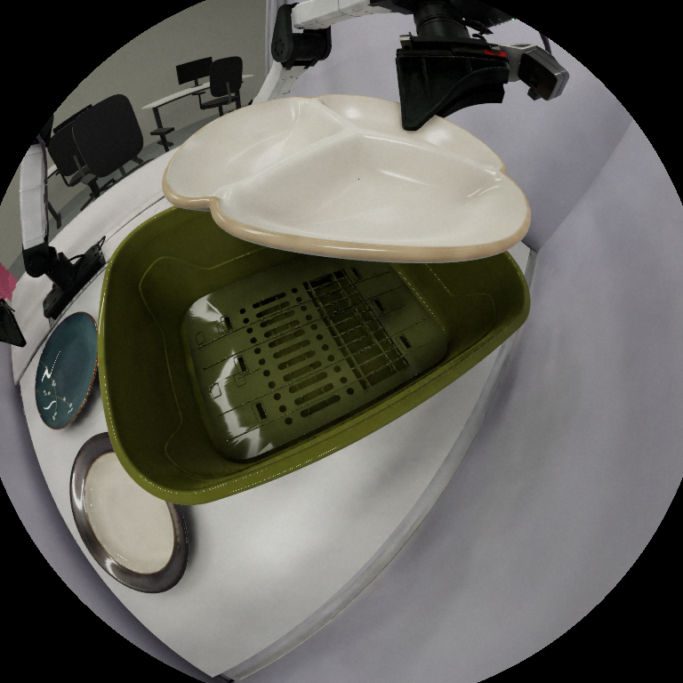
Operator: What distance is there between the teal blue round plate at pixel x=77, y=344 and pixel x=502, y=264?
Robot: 659 millimetres
Operator: What distance is there between pixel x=196, y=202 and pixel x=197, y=321?
Robot: 276 millimetres
Operator: What distance is there between pixel x=519, y=195 and pixel x=172, y=426?
Robot: 317 millimetres
Operator: What distance is there between pixel x=212, y=325 and pixel x=429, y=388?
Robot: 285 millimetres
